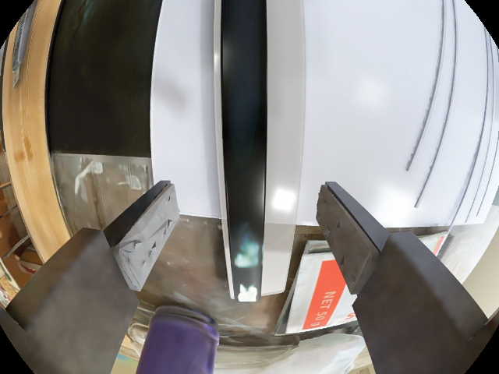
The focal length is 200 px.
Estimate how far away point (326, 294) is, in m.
0.169
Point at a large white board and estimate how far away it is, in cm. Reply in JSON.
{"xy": [365, 128], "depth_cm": 12.0}
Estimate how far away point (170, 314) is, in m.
0.190
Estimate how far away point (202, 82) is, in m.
0.110
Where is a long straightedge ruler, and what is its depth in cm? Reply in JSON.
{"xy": [255, 115], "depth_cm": 10.5}
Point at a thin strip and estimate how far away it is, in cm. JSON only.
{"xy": [444, 130], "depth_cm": 11.2}
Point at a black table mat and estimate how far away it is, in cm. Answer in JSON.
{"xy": [100, 104], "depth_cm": 11.3}
